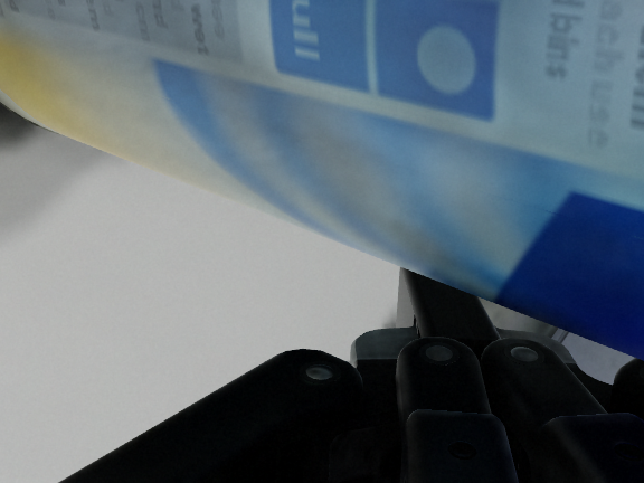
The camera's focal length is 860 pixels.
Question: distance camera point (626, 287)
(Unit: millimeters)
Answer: 94 mm

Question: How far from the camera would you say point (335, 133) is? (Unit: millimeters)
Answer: 111 mm

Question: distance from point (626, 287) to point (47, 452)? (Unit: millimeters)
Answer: 197 mm

